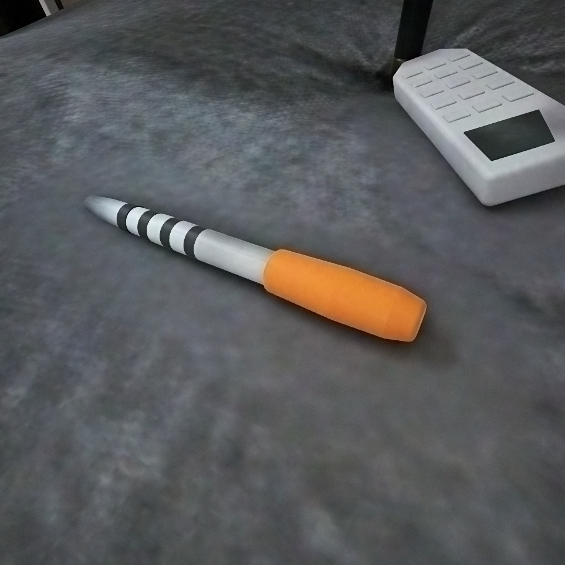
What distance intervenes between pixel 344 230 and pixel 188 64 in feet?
0.633

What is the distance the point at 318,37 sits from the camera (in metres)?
0.293

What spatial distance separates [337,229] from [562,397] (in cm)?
8.8

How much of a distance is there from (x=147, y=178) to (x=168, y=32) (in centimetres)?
19.7

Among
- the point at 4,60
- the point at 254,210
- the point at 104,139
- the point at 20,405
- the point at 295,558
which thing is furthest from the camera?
the point at 4,60

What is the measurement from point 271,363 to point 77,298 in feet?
0.250

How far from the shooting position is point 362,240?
0.139 metres

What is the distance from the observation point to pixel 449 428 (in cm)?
9.4

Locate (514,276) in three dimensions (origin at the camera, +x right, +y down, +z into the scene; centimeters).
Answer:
(7.7, -0.2, 12.0)

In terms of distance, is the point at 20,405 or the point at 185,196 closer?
the point at 20,405

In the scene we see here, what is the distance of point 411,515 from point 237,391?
0.174 ft

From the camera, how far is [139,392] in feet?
0.357

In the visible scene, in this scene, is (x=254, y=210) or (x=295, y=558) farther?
(x=254, y=210)

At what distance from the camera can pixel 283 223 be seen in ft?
0.488

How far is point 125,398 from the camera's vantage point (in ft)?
0.355

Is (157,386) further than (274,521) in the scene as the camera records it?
Yes

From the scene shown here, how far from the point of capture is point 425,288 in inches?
4.81

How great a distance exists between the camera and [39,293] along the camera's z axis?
13.4 centimetres

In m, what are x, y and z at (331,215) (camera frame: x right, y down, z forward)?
(0.020, -0.027, 0.149)

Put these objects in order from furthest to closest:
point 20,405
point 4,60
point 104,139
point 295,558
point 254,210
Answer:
point 4,60, point 104,139, point 254,210, point 20,405, point 295,558

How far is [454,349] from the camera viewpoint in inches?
4.22

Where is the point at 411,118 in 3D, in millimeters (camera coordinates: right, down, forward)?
(72, -91, 203)

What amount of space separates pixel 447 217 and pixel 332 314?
6.9 cm
